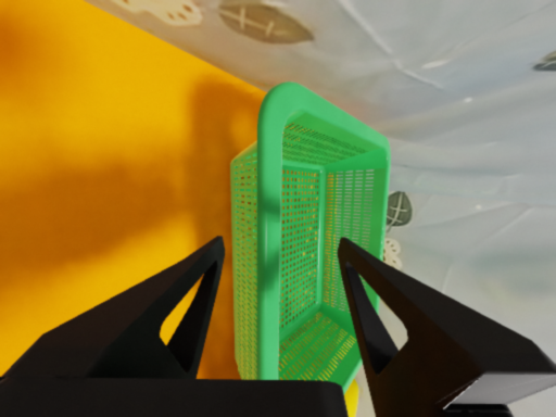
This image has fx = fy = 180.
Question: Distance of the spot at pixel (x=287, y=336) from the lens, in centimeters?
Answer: I'd say 29.4 centimeters.

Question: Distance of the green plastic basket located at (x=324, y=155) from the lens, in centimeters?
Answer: I'd say 26.4 centimeters.

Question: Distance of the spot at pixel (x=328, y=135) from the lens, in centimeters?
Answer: I'd say 19.0 centimeters.

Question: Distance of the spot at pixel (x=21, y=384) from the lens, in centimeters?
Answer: I'd say 3.6 centimeters.

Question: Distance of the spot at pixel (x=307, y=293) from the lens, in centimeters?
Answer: I'd say 33.8 centimeters.

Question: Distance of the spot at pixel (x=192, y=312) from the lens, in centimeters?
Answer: I'd say 9.1 centimeters.

